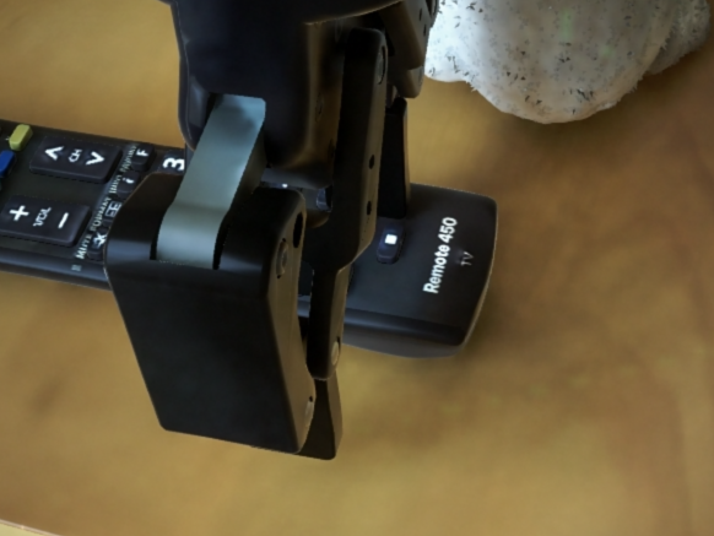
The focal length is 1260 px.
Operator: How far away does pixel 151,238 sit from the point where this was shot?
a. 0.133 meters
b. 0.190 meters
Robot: b
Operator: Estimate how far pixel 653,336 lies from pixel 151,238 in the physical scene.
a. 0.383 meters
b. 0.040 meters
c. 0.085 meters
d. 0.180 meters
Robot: d
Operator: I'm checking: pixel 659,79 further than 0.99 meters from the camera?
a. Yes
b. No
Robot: b
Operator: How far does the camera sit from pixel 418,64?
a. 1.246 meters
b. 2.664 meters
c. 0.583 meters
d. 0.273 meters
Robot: d
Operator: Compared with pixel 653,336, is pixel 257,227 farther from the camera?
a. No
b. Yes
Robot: a
